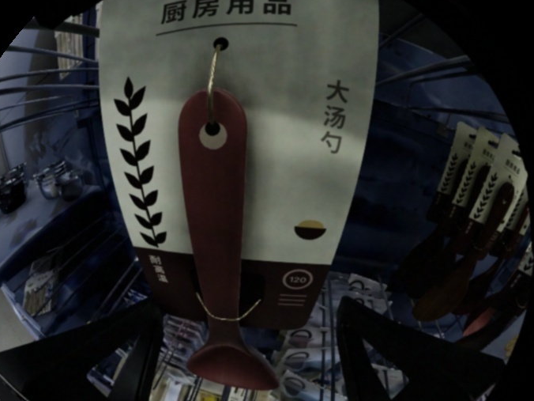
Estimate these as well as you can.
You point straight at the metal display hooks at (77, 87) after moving 0.191 m left and 0.164 m up.
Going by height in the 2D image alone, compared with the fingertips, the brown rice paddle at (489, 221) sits higher.
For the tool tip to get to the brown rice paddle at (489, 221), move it 0.242 m right, 0.034 m up and 0.038 m forward.
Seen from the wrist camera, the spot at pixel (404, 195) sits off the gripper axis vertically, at 0.008 m up.
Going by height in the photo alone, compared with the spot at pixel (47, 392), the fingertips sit higher.
